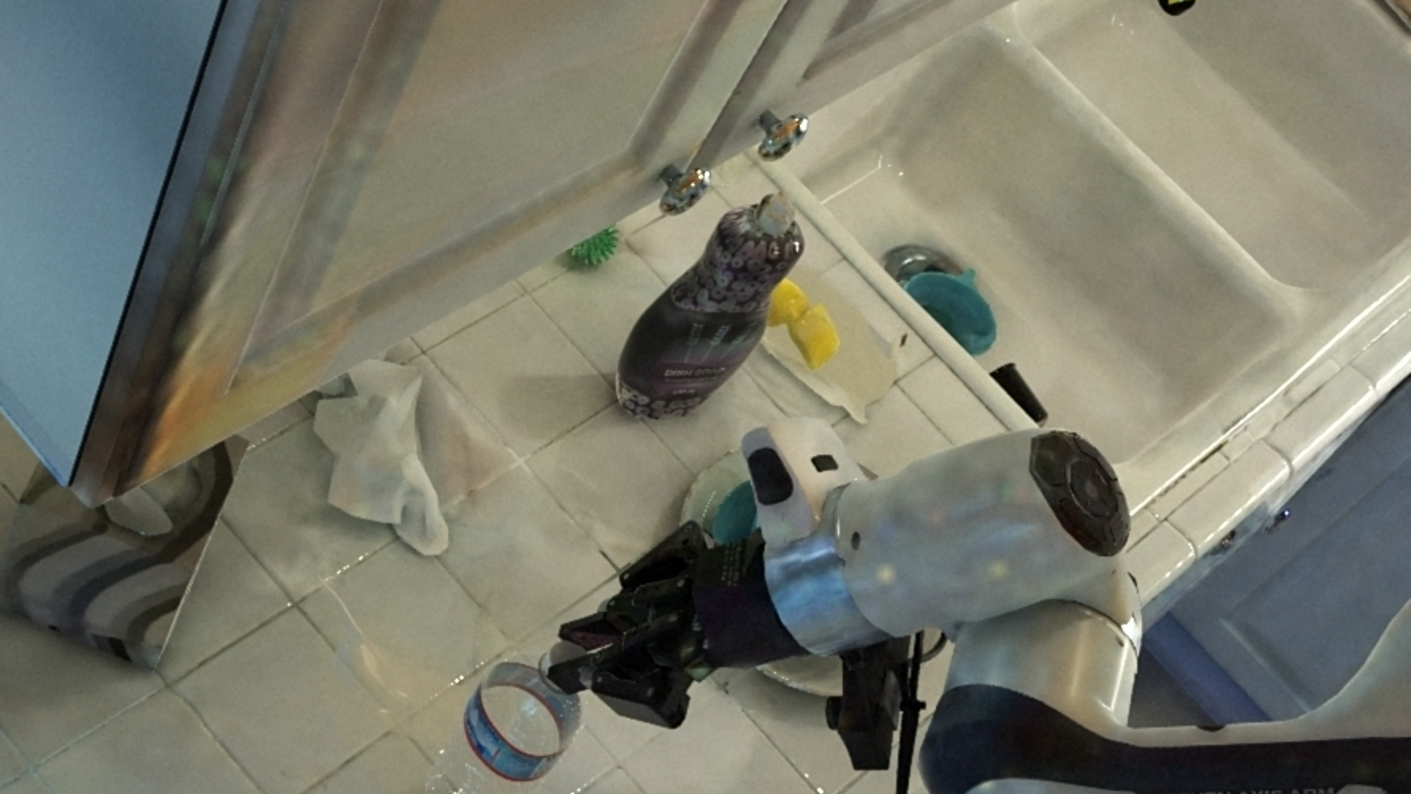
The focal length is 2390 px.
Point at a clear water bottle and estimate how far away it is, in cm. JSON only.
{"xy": [498, 778], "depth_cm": 148.4}
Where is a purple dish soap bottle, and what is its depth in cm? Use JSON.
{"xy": [683, 339], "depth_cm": 174.4}
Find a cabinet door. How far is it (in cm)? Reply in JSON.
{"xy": [331, 225], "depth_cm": 98.3}
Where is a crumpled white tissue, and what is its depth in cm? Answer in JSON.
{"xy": [385, 438], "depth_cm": 168.3}
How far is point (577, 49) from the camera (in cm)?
101.0
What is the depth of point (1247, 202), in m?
2.537
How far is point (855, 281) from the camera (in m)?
1.983
